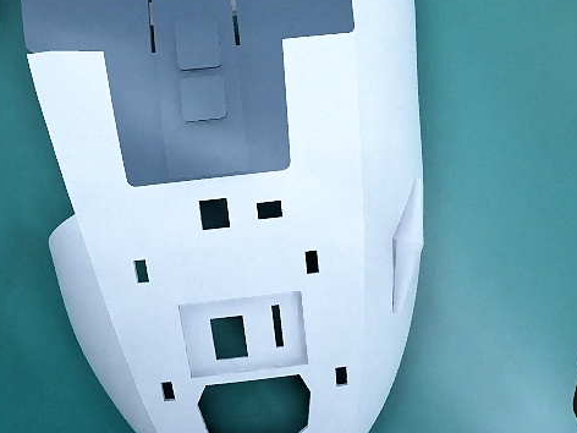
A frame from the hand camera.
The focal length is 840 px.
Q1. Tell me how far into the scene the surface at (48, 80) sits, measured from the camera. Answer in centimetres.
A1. Roughly 11.6 centimetres.

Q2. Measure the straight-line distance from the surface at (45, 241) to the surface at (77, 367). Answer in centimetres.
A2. Best guess: 2.3 centimetres.

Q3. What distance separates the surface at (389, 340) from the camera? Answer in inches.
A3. Around 5.4 inches.

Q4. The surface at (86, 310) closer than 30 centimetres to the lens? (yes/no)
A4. yes

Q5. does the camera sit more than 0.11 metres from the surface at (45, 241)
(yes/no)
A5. yes

